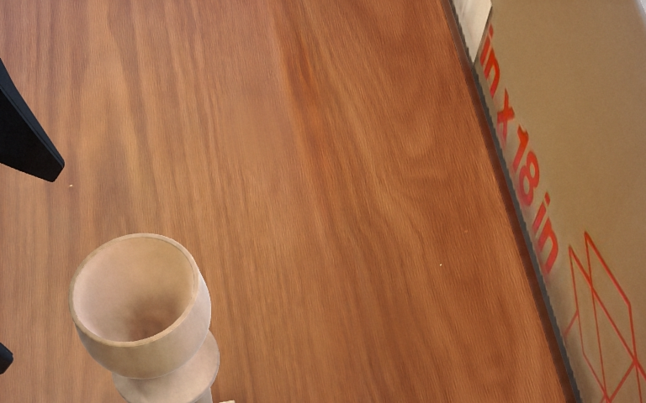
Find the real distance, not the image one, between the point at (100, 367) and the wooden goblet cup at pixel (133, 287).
0.191 m
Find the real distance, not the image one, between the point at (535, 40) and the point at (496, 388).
0.185 m
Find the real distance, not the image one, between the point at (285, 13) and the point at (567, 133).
0.224 m
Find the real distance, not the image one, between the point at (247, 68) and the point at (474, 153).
0.151 m
